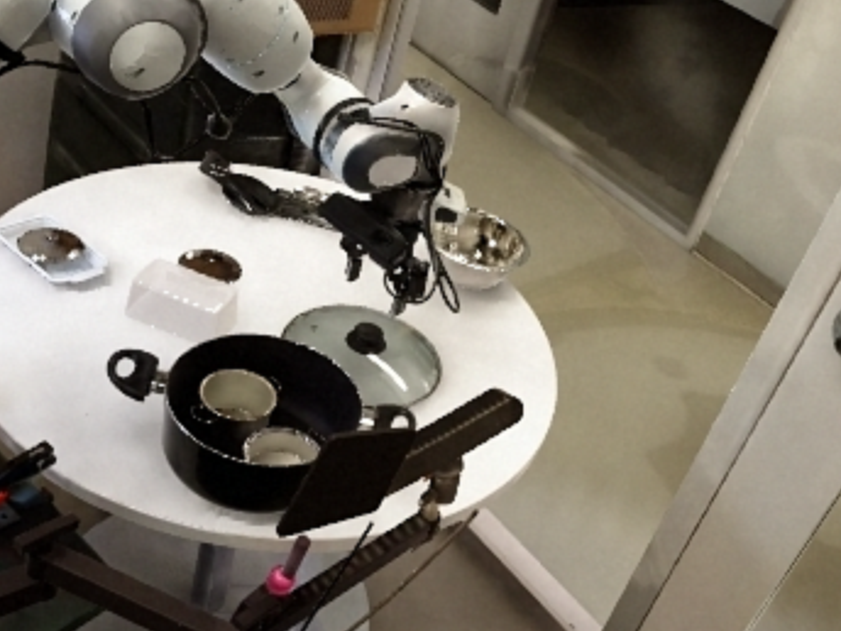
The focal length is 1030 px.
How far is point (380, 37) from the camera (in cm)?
211.6
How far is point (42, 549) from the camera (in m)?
0.862
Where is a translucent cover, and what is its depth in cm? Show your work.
Location: (199, 299)
Edges: (132, 282), (236, 323)
Size in the image = √((236 − 132)² + (323 − 282)²) = 112 px
Actual size ≈ 15.9 cm
Depth = focal length × actual size / size in the image = 1030 × 15.9 / 112 = 146.2 cm
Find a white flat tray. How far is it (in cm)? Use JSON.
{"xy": [6, 231], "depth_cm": 155.2}
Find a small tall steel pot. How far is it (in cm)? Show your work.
Location: (228, 407)
Edges: (200, 397), (268, 423)
Size in the image = √((268 − 200)² + (423 − 397)²) = 73 px
Actual size ≈ 9.2 cm
Depth = focal length × actual size / size in the image = 1030 × 9.2 / 73 = 129.8 cm
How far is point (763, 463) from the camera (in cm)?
169.3
